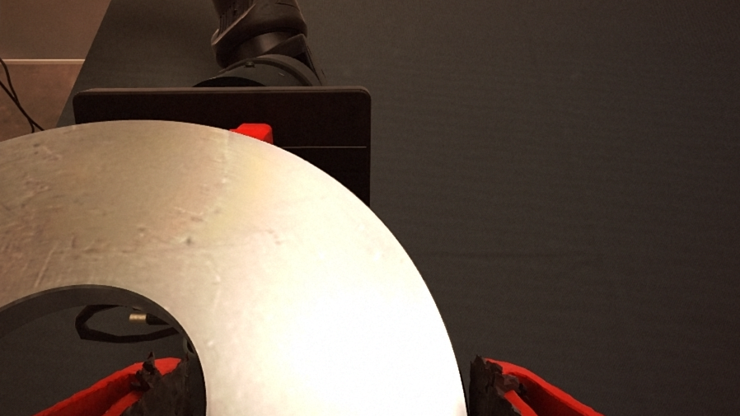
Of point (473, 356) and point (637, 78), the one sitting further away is point (637, 78).
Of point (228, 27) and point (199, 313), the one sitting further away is point (228, 27).
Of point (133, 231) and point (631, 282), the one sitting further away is point (631, 282).
